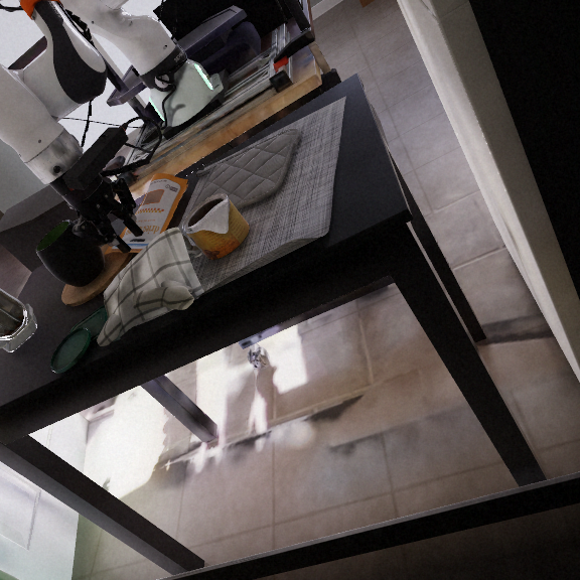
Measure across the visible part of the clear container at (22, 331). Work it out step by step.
Actual span ≈ 8.7 cm
Endpoints: (4, 349), (33, 314)
Apparent span = √((33 − 4)² + (349 − 314)²) = 45 px
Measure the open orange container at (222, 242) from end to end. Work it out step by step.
Actual span ≈ 8.1 cm
Endpoints: (196, 245), (236, 209)
Apparent span = √((236 − 196)² + (245 − 209)²) = 54 px
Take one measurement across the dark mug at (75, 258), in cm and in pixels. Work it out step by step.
Actual span ≈ 13.5 cm
Endpoints: (50, 229), (93, 280)
Apparent span = √((93 − 50)² + (280 − 229)²) = 67 px
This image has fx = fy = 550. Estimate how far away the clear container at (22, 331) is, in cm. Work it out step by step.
Distance = focal length × actual span ÷ apparent span = 550 × 8.7 ÷ 45 = 106.3 cm
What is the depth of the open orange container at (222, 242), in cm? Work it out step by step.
Distance = focal length × actual span ÷ apparent span = 550 × 8.1 ÷ 54 = 82.5 cm
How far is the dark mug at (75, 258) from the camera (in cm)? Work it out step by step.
Distance = focal length × actual span ÷ apparent span = 550 × 13.5 ÷ 67 = 110.8 cm
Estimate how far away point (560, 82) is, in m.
0.659
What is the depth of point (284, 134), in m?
1.005
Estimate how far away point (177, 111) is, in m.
1.329
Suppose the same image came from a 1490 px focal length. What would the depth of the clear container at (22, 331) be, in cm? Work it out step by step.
Distance = focal length × actual span ÷ apparent span = 1490 × 8.7 ÷ 45 = 288.1 cm
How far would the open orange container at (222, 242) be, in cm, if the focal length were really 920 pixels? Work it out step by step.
Distance = focal length × actual span ÷ apparent span = 920 × 8.1 ÷ 54 = 138.0 cm
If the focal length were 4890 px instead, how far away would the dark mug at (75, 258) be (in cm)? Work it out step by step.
Distance = focal length × actual span ÷ apparent span = 4890 × 13.5 ÷ 67 = 985.3 cm
